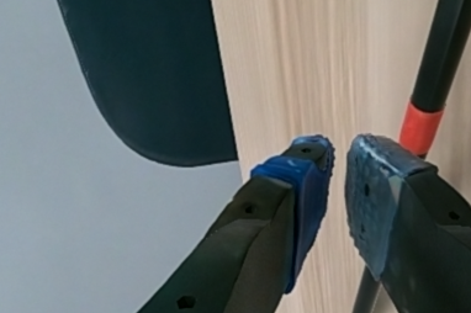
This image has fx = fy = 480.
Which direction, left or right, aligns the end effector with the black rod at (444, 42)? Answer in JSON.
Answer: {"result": "right"}
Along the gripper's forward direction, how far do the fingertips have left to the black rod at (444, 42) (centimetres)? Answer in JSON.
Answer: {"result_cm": 3.0}
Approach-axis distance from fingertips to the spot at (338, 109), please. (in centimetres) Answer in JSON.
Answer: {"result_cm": 11.3}
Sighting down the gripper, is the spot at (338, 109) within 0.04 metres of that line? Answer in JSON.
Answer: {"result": false}
